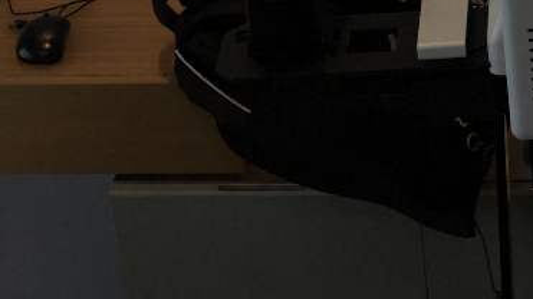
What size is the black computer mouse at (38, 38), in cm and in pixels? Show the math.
Actual span ≈ 6.8 cm
Edge pixels: (17, 38), (68, 38)
Span in pixels = 68 - 17 = 51 px
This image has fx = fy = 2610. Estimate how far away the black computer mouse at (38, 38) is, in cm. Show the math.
Distance = focal length * actual span / span in pixels = 2610 * 6.8 / 51 = 348.0 cm
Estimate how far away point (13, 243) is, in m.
4.017
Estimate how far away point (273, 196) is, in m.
3.466
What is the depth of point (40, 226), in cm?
399.4
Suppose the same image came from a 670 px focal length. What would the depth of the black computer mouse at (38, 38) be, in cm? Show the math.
Distance = focal length * actual span / span in pixels = 670 * 6.8 / 51 = 89.3 cm
